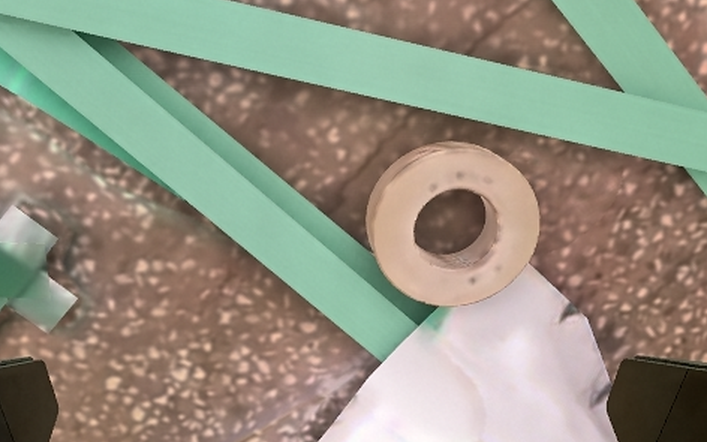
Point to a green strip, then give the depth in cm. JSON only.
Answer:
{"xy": [207, 195], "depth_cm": 19.6}

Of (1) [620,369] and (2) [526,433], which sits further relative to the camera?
(2) [526,433]

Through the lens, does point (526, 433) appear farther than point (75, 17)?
Yes

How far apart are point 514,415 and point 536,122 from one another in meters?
0.083

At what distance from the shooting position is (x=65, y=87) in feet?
0.606

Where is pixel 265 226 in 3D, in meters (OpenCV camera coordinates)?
(-0.024, 0.002, 0.199)

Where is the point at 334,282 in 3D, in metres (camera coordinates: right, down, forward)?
(-0.005, 0.017, 0.206)

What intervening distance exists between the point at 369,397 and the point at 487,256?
0.054 m

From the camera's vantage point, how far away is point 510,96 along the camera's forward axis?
0.194 metres

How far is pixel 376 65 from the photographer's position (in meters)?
0.188

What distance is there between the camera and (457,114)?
0.194 m

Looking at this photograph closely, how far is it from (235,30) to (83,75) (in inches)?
1.62

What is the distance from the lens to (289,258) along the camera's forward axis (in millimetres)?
203

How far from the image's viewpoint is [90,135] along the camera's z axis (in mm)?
194

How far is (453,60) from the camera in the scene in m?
0.190

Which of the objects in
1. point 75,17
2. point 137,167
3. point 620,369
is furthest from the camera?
point 137,167

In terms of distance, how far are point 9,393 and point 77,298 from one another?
119 millimetres

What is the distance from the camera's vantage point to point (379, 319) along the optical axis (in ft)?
0.688
